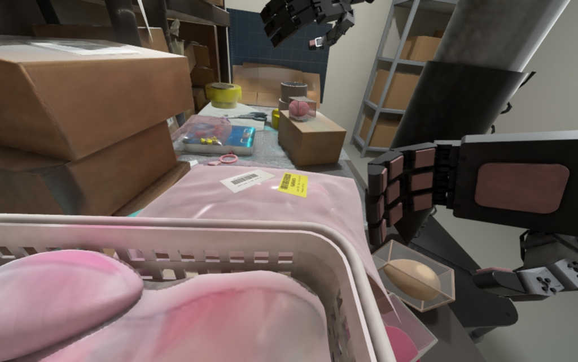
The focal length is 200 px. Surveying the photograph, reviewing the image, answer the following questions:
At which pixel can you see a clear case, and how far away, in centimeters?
[299,108], 46.6 centimeters

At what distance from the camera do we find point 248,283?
0.09 m

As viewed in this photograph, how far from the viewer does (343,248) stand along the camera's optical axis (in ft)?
0.29

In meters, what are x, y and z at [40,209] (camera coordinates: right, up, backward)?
(-0.198, -0.023, -0.157)

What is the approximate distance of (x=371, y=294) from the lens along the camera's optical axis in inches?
2.81

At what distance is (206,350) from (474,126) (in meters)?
0.54

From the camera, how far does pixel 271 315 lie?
3.10 inches

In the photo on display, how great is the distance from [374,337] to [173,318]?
76mm

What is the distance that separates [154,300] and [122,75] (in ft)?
0.65

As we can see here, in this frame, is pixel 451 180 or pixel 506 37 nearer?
pixel 451 180

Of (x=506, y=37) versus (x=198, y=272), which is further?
(x=506, y=37)

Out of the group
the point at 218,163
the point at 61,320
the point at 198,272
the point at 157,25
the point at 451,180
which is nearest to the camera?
the point at 61,320

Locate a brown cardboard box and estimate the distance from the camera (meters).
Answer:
(312, 137), 0.438 meters

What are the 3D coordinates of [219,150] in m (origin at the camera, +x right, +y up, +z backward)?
(-0.166, 0.072, -0.475)

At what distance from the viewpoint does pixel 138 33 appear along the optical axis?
0.30 meters

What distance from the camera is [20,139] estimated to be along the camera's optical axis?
152mm

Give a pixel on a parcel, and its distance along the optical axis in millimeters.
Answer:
[84, 85], 153 millimeters

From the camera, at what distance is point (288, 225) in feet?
0.32

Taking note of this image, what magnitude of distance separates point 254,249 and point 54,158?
18.4 centimetres

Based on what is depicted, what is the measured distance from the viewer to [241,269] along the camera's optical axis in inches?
4.16
